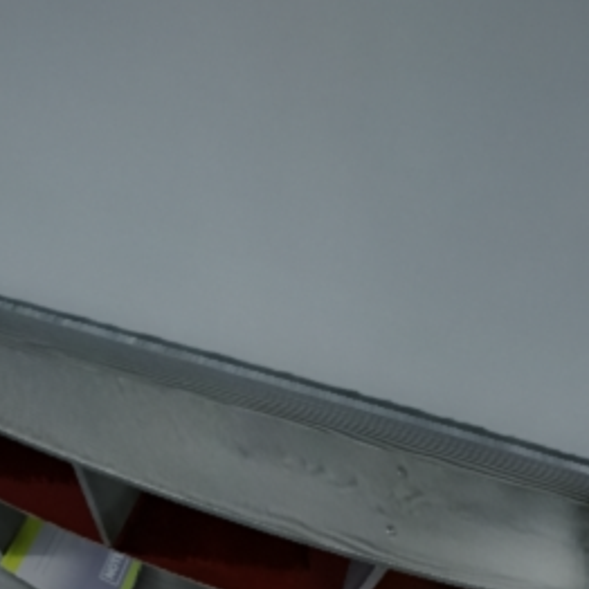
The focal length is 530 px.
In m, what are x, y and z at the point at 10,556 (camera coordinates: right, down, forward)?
(-0.555, 0.509, 0.851)

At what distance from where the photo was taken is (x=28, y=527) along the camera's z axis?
2.982ft

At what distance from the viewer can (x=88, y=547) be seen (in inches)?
35.19

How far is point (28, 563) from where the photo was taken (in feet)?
2.775

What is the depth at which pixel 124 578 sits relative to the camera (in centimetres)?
85.4

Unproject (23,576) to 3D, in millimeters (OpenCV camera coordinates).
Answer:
(-511, 533, 821)

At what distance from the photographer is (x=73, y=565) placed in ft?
2.814

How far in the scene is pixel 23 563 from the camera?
33.24 inches

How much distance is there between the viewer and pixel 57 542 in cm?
89.1

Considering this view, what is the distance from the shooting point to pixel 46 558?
860 millimetres

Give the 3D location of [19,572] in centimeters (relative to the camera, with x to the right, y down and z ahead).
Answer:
(-52.4, 52.8, 82.7)

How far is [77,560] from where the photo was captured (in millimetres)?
867
